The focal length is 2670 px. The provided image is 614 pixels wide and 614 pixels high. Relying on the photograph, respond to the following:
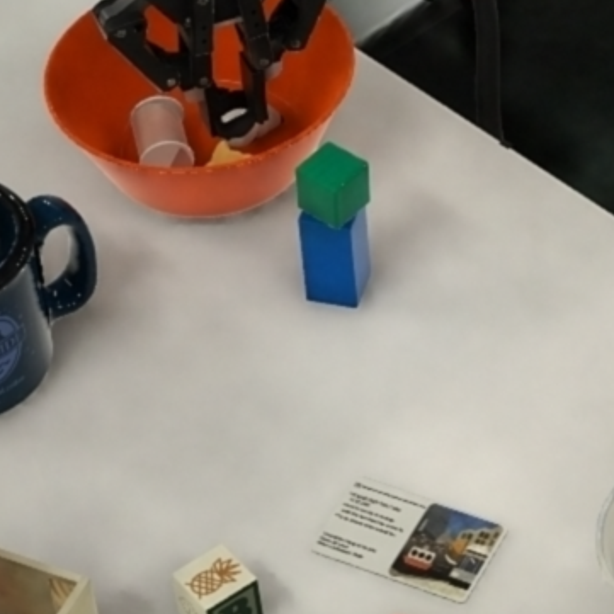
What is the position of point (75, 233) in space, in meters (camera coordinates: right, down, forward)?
(-0.123, -0.039, 1.422)

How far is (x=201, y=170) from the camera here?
1.44m

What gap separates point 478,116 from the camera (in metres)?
2.69

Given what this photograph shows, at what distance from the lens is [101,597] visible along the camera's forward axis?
1323 mm

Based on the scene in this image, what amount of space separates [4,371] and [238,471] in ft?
0.44

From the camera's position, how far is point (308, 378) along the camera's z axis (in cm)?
141.8

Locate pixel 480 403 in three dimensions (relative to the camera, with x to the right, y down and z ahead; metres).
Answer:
(0.091, 0.051, 1.394)

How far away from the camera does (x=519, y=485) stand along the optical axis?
1.35 metres

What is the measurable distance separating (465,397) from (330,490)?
93 mm

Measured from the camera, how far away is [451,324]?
1437 millimetres

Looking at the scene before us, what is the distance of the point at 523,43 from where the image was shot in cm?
282.1

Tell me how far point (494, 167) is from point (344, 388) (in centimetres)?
18.9

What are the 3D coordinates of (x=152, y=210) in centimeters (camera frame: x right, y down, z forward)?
(-8.8, -5.5, 152.3)

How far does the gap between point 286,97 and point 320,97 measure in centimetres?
3.8

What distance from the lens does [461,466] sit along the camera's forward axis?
53.69 inches

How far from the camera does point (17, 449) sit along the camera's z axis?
1399 millimetres

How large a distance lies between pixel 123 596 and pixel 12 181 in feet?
1.06
